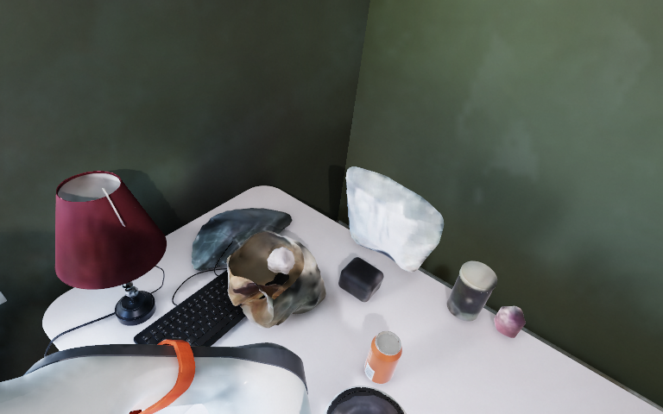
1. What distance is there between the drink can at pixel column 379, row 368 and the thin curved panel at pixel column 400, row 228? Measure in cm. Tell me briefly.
Looks like 34 cm.
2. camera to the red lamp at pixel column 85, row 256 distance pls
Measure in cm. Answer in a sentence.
It's about 68 cm away.
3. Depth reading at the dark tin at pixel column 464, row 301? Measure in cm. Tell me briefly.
About 94 cm from the camera.
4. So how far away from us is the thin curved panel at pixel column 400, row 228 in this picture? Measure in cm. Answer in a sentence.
It's about 96 cm away.
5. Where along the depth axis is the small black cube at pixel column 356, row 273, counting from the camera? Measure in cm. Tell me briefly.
Roughly 97 cm from the viewpoint.
